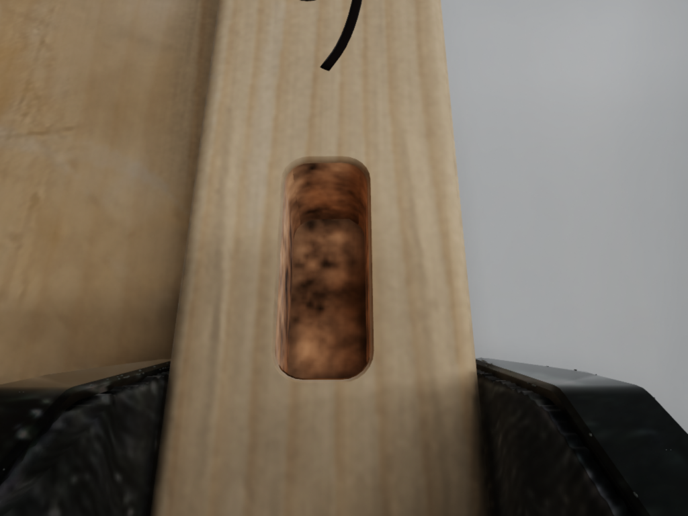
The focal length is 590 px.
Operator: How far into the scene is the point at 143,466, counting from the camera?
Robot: Approximately 2 inches.
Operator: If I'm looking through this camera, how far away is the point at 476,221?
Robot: Approximately 5 inches.
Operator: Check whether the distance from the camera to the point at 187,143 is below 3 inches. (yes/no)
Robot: No.
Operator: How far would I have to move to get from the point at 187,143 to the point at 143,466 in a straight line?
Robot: Approximately 3 inches.
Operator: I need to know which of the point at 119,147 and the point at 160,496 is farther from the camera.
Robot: The point at 119,147.
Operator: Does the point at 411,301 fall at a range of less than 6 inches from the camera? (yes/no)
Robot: Yes.
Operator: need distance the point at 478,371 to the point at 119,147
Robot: Approximately 3 inches.
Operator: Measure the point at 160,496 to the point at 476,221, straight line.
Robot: Approximately 4 inches.
